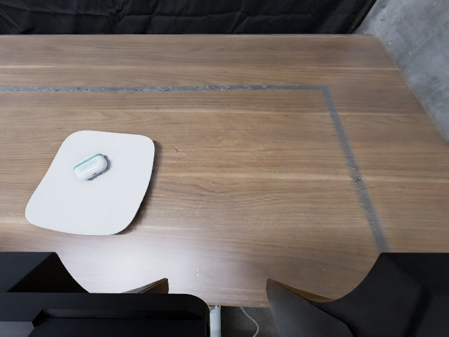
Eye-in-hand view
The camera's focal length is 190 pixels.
**What is the fingertip distance to the white earbud case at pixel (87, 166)? In millimetres, please.**
355 millimetres

**Tell me whether the white dish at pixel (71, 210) is left or right of the end effector.**
left

**What distance is the spot at pixel (255, 302) from the robot's fingertips? In millimetres, please.**
209 millimetres

**Is the spot at pixel (243, 182) to your left, gripper-wise?**
nope

**How far are the tips of the gripper jaws from the spot at pixel (436, 236)? In millimetres, please.**
437 millimetres

**What forward distance along the tool axis separates the fingertips from the white dish? In millimetres, please.**
197 millimetres

